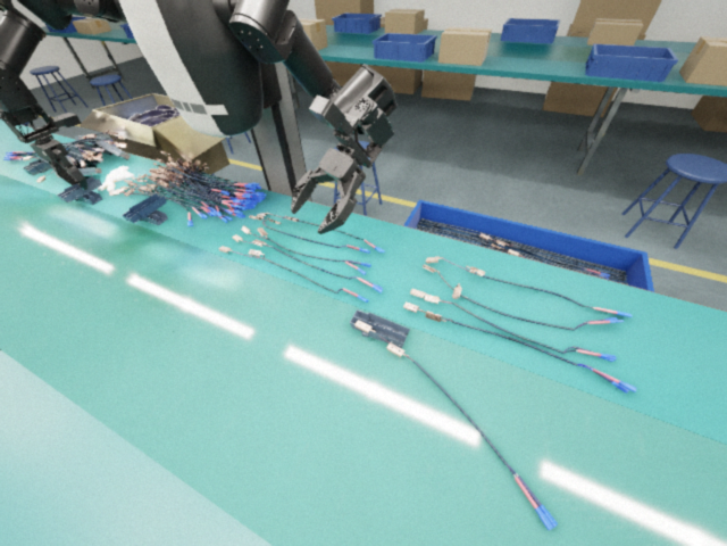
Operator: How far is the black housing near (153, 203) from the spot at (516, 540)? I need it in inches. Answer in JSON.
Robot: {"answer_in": 49.5}
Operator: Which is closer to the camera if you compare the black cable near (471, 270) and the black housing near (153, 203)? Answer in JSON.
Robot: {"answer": "black cable"}
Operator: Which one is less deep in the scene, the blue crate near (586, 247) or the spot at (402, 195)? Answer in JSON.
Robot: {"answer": "blue crate near (586, 247)"}
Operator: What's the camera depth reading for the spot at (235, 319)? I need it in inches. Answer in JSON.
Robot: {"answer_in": 29.8}
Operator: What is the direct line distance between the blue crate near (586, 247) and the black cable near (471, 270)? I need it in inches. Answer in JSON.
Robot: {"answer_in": 25.3}
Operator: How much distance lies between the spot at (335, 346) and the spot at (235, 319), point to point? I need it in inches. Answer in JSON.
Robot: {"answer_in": 10.4}
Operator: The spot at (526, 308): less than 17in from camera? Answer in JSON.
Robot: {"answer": false}
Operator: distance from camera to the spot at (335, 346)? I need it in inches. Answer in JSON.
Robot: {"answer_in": 27.4}
